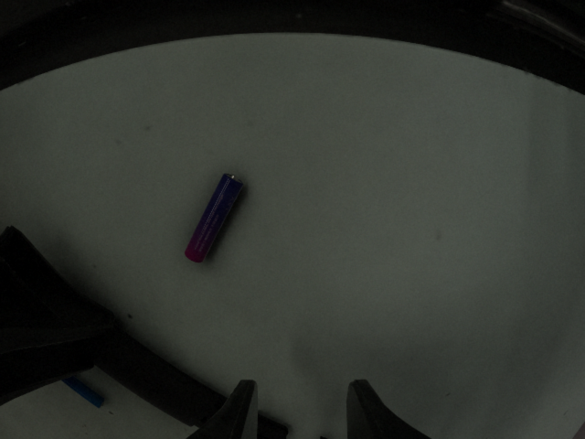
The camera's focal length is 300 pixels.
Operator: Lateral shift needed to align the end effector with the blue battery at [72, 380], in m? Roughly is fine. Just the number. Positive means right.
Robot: -0.17
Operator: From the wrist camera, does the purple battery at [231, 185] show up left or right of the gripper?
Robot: left
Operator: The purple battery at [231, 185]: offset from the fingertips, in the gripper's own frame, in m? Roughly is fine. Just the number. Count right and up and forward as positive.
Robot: [-0.03, 0.09, 0.01]
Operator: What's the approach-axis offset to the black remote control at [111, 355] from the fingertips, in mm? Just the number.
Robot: 37
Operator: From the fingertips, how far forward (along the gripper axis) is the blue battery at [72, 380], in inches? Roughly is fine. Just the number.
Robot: 2
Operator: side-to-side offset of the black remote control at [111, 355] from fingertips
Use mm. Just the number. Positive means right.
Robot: -110
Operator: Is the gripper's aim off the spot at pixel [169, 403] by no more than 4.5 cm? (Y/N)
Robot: N
